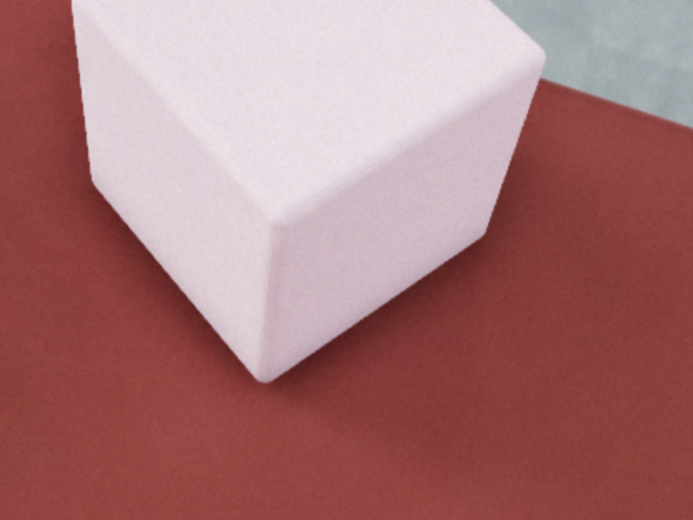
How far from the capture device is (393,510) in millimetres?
202

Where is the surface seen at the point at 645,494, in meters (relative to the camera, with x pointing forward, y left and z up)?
(0.208, -0.047, -0.037)

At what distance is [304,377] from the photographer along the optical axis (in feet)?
0.696

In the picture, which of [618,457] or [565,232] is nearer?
[618,457]

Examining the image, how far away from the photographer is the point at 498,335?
22.0 cm

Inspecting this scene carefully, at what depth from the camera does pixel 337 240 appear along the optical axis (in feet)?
0.607

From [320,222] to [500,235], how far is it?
6.1 cm

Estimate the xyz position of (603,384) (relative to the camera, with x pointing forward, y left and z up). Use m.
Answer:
(0.217, -0.042, -0.020)

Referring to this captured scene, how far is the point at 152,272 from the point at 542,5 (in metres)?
1.112

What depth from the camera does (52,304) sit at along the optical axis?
0.703ft

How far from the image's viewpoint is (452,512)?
0.203 meters

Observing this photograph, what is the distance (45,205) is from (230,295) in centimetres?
4.5

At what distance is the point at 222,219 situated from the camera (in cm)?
18.4

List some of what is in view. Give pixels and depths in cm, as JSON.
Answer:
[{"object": "pink cube", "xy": [334, 87], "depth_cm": 18.0}]

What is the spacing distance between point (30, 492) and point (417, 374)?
6.4 centimetres

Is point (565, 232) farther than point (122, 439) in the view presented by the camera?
Yes

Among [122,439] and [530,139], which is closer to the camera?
[122,439]

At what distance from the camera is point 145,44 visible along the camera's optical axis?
181 mm
